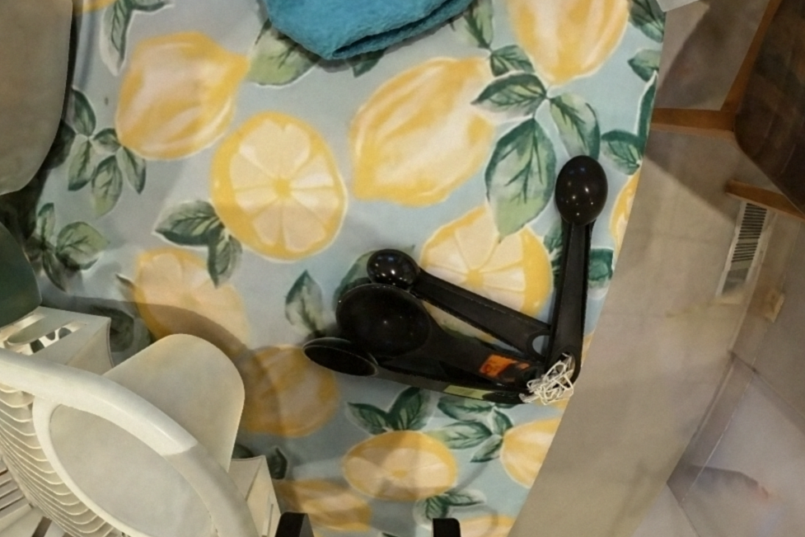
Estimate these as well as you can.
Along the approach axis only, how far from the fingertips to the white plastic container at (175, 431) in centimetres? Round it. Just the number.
4

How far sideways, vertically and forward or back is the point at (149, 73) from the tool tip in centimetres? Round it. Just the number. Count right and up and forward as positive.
-14, 14, 15

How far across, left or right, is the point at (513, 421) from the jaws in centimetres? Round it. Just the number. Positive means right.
8

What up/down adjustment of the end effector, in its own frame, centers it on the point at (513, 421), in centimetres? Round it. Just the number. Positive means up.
-9

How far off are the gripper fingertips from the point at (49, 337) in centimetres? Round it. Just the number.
31

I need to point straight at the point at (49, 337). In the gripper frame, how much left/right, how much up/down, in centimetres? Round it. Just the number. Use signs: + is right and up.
-28, -4

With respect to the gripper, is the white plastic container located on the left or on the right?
left

